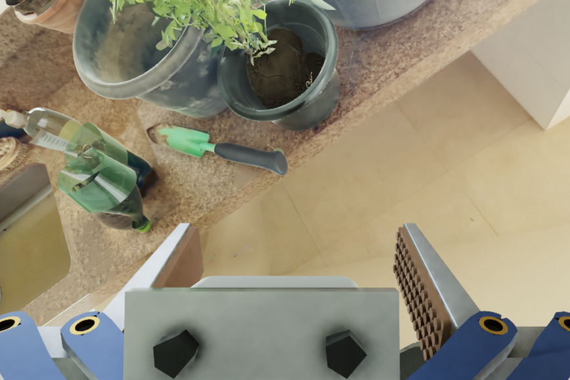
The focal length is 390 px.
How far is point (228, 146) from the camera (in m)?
0.71
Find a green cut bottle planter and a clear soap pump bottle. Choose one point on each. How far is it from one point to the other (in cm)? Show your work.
Green cut bottle planter: at (75, 182), depth ≈ 69.4 cm
Clear soap pump bottle: at (59, 129), depth ≈ 85.1 cm
Offset across the image ≈ 17.7 cm
Depth offset = 85.1 − 69.4 = 15.7 cm
Straight-line distance = √(offset across the image² + depth offset²) = √(17.7² + 15.7²) = 23.7 cm
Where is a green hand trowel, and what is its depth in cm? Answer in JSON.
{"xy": [271, 160], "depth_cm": 65.4}
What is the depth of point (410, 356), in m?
1.01
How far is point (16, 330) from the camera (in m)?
0.09
